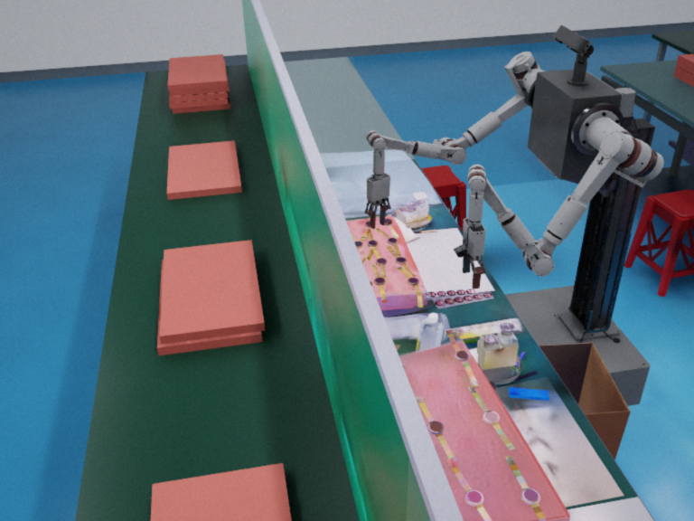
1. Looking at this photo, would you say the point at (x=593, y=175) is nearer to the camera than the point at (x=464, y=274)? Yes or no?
Yes.
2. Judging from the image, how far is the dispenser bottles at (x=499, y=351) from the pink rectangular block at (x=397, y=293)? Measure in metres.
0.41 metres.
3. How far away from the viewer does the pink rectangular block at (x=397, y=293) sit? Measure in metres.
2.31 metres.
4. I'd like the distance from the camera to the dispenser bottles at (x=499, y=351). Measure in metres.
2.05 metres.
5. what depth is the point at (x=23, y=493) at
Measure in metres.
2.70 metres.
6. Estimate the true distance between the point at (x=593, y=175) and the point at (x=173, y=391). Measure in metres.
1.35 metres.
